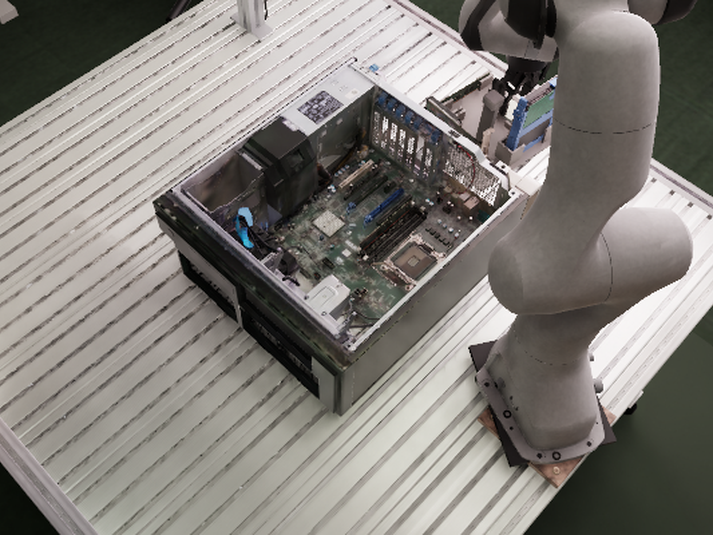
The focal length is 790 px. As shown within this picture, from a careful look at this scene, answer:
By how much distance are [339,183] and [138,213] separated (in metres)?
0.368

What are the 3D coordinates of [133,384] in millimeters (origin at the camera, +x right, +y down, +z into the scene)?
(-356, 186, 1248)

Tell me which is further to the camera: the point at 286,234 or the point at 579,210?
the point at 286,234

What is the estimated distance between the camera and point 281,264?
4.152 feet

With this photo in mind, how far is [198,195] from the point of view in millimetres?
1288

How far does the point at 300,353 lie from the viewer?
3.838 feet

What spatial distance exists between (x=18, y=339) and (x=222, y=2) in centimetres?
86.5

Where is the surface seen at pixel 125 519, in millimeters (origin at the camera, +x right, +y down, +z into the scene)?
(-336, 366, 1138)

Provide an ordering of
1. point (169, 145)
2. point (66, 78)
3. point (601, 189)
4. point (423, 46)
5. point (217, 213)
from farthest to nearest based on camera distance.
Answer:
point (66, 78)
point (423, 46)
point (169, 145)
point (217, 213)
point (601, 189)

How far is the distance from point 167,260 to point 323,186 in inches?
11.96

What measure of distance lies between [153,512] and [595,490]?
128.0 cm

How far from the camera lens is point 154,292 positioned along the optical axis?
1.350 metres

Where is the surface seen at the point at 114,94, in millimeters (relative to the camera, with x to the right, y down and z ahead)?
(-485, -347, 1570)

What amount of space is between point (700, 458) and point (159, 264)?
1.518m

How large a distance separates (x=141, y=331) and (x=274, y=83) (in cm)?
59.6

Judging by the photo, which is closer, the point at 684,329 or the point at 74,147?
the point at 684,329

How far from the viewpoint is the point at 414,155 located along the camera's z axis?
1414 mm

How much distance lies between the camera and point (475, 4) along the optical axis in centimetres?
118.5

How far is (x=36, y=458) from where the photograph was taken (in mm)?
1182

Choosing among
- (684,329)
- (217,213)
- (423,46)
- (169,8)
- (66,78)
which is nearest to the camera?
(217,213)

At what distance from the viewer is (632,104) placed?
2.658ft

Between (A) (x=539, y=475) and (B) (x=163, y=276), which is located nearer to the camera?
(A) (x=539, y=475)

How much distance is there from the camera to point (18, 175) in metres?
1.457
